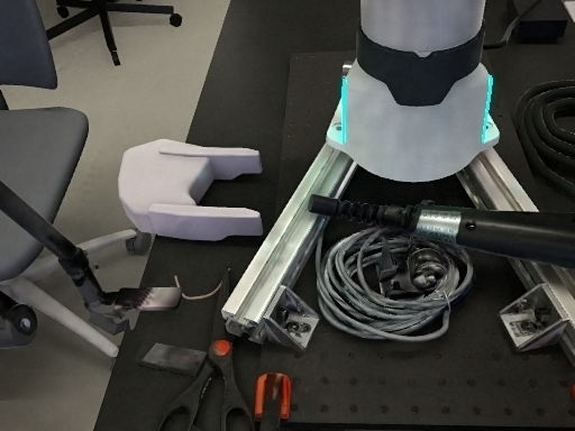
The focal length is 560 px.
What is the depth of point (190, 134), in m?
0.787
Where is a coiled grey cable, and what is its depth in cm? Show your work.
Pixel: (348, 245)
Endpoints: (315, 271), (465, 298)
Apparent span = √((465 − 315)² + (298 − 271)²) = 152 px
Actual span ≈ 14.6 cm
Depth = focal length × actual span ÷ apparent span = 560 × 14.6 ÷ 152 = 53.8 cm
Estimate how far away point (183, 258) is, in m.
0.623
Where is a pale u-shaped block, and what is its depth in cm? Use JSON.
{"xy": [182, 175], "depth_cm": 66.4}
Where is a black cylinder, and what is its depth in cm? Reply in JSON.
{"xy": [545, 237], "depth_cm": 48.1}
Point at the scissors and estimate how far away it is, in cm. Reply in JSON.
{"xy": [226, 352], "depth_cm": 51.8}
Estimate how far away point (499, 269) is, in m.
0.561
